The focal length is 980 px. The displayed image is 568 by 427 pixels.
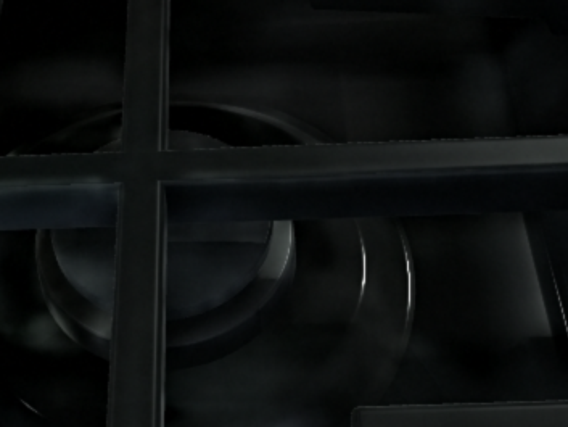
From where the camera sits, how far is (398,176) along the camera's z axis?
0.21 meters

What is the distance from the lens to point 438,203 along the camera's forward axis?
0.712 feet

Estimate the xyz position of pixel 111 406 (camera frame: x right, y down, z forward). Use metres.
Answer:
(-0.031, 0.035, 0.175)

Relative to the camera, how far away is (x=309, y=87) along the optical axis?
0.29m

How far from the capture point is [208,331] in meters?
0.22

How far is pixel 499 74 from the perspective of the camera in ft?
0.97

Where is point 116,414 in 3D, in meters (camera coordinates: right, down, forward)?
(-0.030, 0.036, 0.174)

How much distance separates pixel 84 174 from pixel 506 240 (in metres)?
0.12

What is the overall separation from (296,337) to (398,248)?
0.136 ft

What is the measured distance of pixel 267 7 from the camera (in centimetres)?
31.4

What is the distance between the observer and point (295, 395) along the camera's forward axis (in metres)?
0.23

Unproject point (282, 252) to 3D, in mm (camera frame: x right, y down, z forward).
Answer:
(-1, 9, 236)

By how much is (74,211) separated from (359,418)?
78 mm

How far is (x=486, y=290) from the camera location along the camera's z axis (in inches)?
9.94

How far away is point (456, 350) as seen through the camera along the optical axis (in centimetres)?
24.2
